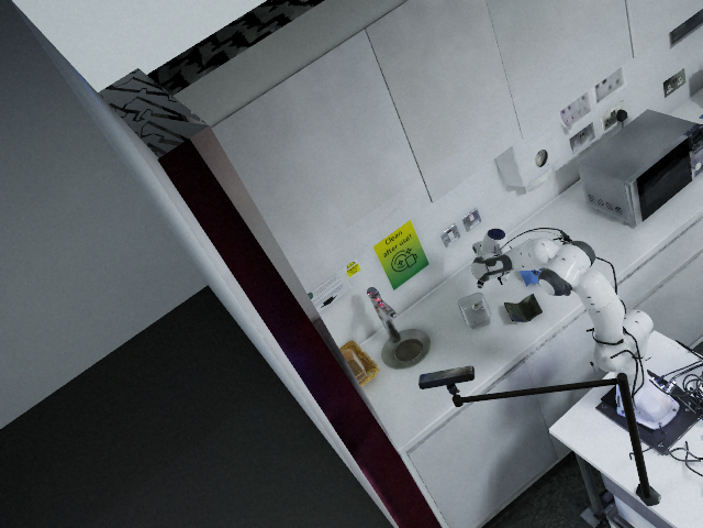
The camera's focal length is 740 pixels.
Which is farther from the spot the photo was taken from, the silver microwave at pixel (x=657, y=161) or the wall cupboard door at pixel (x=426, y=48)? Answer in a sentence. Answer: In this photo, of the silver microwave at pixel (x=657, y=161) and the wall cupboard door at pixel (x=426, y=48), the more distant one is the silver microwave.
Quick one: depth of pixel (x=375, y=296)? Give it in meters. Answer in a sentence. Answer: Seen from the camera, pixel (x=375, y=296) lies at a depth of 3.02 m.
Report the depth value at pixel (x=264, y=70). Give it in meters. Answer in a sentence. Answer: The distance from the camera to pixel (x=264, y=70) is 2.20 m.
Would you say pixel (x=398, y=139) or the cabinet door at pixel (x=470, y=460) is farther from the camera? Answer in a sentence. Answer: Checking pixel (x=398, y=139) against the cabinet door at pixel (x=470, y=460), the farther from the camera turns out to be the cabinet door at pixel (x=470, y=460).
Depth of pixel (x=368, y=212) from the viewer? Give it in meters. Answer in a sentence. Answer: Pixel (x=368, y=212) lies at roughly 2.61 m from the camera.
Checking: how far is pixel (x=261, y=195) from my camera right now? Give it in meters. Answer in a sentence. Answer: Pixel (x=261, y=195) lies at roughly 2.37 m from the camera.
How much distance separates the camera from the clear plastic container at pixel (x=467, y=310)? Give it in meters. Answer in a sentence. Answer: Measured from the camera, the clear plastic container at pixel (x=467, y=310) is 3.17 m away.
